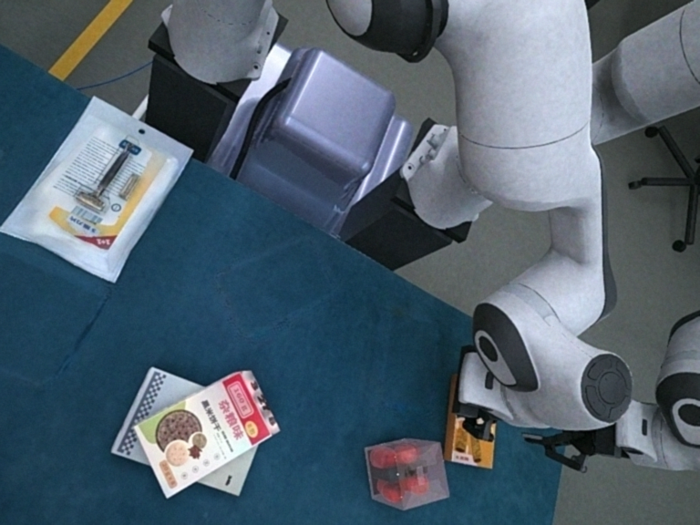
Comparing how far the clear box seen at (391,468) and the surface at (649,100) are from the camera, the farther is the clear box seen at (391,468).
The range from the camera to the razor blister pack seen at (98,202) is 31 in.
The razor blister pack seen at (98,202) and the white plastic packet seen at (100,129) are 5 in apart.
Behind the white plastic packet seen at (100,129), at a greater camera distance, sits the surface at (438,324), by 7 in.
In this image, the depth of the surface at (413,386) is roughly 37 in.
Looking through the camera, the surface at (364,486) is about 34 in away.
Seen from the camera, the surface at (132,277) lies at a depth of 31 in.
